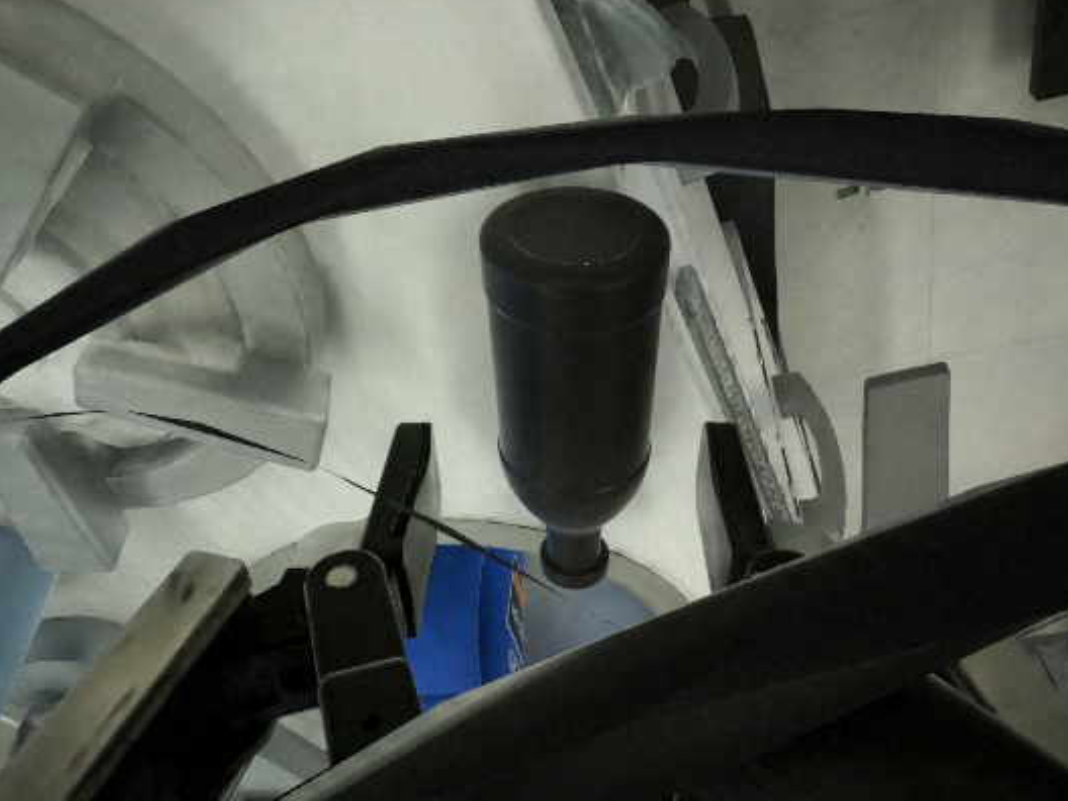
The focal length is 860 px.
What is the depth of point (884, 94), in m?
1.074
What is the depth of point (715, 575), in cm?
15.1
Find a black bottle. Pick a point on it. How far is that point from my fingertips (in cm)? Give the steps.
Where the fingertips would meet: at (569, 447), depth ~ 17.4 cm
Black bottle: at (609, 259), depth ~ 14.4 cm
Forward = object depth - fingertip depth = 14.4 - 17.4 = -3.0 cm
Right of the fingertips ~ 0.7 cm
Down from the fingertips ~ -3.3 cm
Distance = sqrt(forward**2 + right**2 + down**2) = sqrt((-3.0)**2 + 0.7**2 + (-3.3)**2) = 4.5 cm
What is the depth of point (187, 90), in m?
0.147
